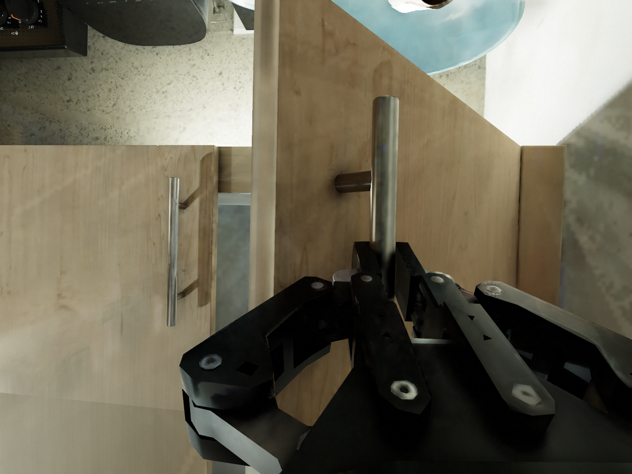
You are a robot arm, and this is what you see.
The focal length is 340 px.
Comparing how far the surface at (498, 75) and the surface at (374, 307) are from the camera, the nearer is the surface at (374, 307).
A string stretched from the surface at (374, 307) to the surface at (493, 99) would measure 71.9 cm.
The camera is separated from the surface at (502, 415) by 7.1 cm.
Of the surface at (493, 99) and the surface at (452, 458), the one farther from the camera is the surface at (493, 99).
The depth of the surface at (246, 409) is 8.0 cm.
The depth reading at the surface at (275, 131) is 14.7 cm.
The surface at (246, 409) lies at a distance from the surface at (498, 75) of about 75.7 cm.
